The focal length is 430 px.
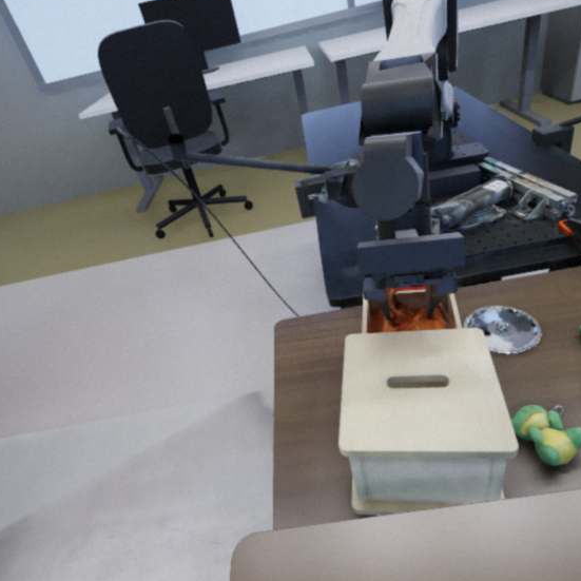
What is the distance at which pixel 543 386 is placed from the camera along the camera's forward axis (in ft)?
1.68

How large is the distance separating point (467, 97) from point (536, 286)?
104.4cm

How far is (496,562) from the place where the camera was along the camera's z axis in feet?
0.90

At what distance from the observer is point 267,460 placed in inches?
52.23

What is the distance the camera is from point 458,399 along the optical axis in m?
0.39

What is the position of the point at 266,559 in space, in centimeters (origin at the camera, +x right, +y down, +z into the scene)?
(-1.7, 18.9, 30.3)

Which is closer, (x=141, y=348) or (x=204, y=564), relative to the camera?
(x=204, y=564)

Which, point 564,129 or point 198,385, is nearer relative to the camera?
point 564,129

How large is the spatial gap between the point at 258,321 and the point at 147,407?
1.864ft

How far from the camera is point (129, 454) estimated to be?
4.782ft

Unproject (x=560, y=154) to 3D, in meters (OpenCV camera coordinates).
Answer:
(0.617, -0.311, 0.971)

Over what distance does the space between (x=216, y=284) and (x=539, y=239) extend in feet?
5.55

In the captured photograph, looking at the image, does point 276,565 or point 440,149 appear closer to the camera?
point 276,565

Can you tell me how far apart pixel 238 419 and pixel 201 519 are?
13.26 inches

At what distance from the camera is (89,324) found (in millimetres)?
2160

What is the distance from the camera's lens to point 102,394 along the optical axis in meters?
1.72

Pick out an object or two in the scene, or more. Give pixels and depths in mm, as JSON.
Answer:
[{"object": "silver pot lid", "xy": [502, 330], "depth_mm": 592}, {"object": "metallic grey cylinder", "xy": [465, 205], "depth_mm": 777}, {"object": "green doll", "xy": [523, 424], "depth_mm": 452}]

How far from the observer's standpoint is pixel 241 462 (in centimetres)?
134.0
